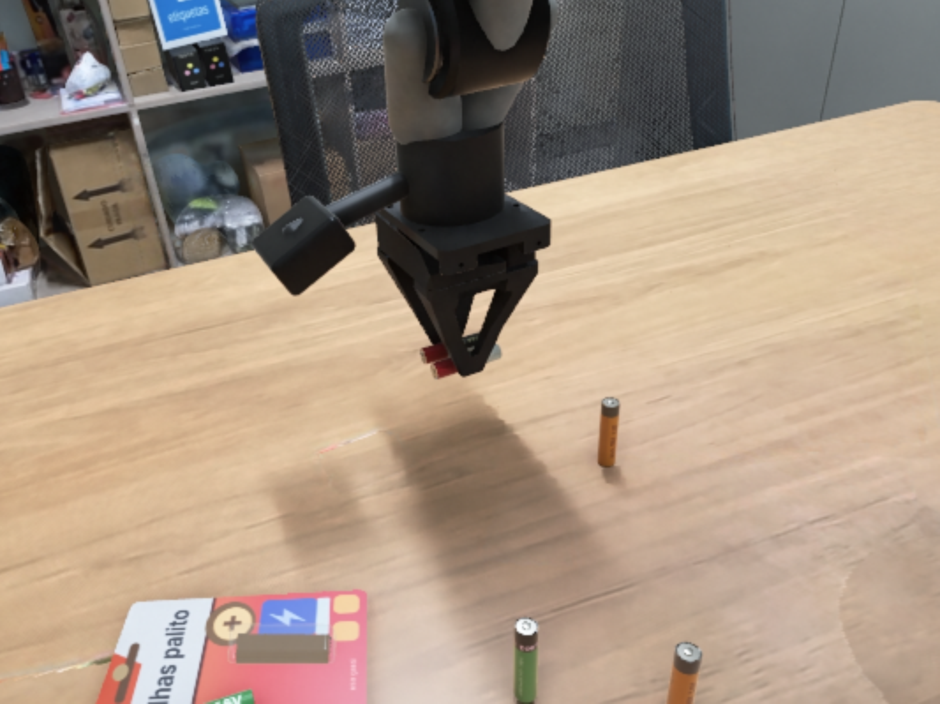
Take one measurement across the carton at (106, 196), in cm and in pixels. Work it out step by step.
Actual size ≈ 28.4 cm
Opposite edges: (38, 214), (146, 187)
Size in pixels = √((146 - 38)² + (214 - 187)²) = 111 px
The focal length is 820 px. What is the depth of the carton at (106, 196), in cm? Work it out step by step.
Distance from the camera = focal length · actual size / size in pixels = 820 · 28.4 / 111 = 209.8 cm
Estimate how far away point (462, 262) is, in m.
0.406
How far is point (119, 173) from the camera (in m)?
2.156
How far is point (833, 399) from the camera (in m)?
0.509
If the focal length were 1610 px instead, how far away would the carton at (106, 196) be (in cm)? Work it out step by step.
Distance from the camera = focal length · actual size / size in pixels = 1610 · 28.4 / 111 = 411.9 cm
